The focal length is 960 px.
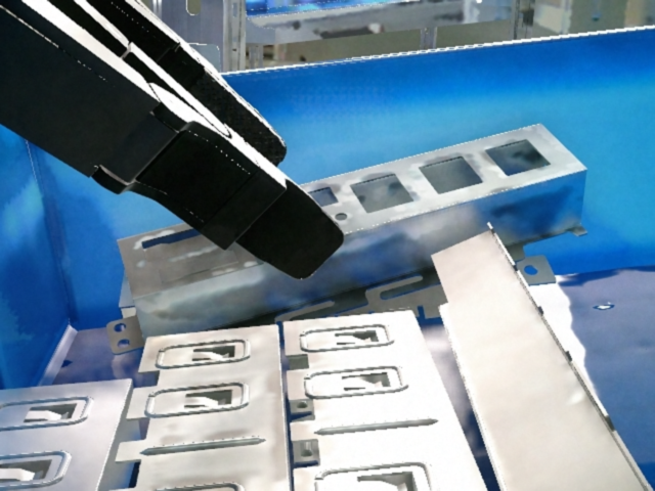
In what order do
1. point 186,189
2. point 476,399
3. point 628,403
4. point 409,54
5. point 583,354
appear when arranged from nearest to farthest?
1. point 476,399
2. point 186,189
3. point 628,403
4. point 583,354
5. point 409,54

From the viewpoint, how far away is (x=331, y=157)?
0.296 metres

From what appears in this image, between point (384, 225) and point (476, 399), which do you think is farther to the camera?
point (384, 225)

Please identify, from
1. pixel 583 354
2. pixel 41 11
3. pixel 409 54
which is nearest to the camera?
pixel 41 11

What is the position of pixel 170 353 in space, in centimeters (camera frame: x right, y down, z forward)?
(-3.8, 2.6, 23.1)

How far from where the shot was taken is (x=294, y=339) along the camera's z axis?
0.232 m

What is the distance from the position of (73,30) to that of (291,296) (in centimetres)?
11.0

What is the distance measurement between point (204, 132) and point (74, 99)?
32mm

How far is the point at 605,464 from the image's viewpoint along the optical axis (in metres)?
0.144

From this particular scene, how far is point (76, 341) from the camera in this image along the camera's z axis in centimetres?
29.6

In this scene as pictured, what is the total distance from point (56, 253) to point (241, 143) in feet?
0.376

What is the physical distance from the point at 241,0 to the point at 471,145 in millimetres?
1222

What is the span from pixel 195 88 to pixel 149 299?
5.7 centimetres

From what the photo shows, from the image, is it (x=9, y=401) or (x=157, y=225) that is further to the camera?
(x=157, y=225)

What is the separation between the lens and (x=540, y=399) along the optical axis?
168 mm

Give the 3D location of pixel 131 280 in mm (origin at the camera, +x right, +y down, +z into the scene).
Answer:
(-50, 9, 245)

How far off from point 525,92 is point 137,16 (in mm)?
121

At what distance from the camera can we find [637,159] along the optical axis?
30.1 cm

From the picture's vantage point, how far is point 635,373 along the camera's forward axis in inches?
9.31

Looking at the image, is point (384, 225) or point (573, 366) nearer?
point (573, 366)

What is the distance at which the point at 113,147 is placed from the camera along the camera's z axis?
0.580 feet

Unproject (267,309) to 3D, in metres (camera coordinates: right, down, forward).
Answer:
(-0.016, 0.017, 0.256)

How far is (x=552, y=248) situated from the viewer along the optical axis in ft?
1.010
